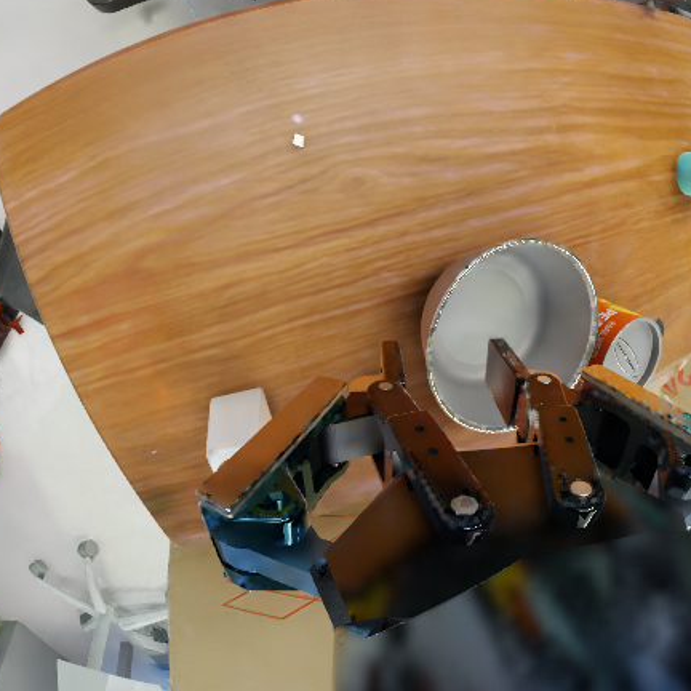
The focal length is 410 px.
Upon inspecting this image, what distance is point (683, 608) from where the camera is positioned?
2.6 centimetres

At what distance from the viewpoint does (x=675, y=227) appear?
266 millimetres

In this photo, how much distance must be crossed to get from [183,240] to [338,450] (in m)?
0.15

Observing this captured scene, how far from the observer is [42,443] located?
102.6 cm

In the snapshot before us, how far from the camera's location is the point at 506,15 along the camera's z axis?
0.616ft

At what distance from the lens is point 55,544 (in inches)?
46.18

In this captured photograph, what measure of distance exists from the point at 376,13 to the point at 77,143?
0.19 metres

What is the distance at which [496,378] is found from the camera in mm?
153

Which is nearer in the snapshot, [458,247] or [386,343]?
[386,343]

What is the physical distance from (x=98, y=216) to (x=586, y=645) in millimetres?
258

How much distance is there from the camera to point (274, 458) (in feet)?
0.29

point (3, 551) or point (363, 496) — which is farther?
point (3, 551)

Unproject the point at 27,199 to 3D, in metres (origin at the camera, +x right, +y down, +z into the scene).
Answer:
(-0.191, -0.085, 0.183)

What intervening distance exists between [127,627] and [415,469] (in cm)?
176.5

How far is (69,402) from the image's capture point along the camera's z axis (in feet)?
3.27

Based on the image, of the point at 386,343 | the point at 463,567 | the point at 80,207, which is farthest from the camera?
the point at 80,207

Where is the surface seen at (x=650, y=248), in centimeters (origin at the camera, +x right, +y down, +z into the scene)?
(25.3, -7.9, 26.8)

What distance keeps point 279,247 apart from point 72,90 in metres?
0.16

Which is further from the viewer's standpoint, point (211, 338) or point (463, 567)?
point (211, 338)

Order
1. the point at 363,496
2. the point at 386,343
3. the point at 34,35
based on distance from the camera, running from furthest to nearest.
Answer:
the point at 34,35, the point at 363,496, the point at 386,343

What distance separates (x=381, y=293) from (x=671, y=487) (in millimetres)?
191

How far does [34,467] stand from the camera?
1049mm

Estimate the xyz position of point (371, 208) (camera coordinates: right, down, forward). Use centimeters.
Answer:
(1.5, -7.8, 22.4)
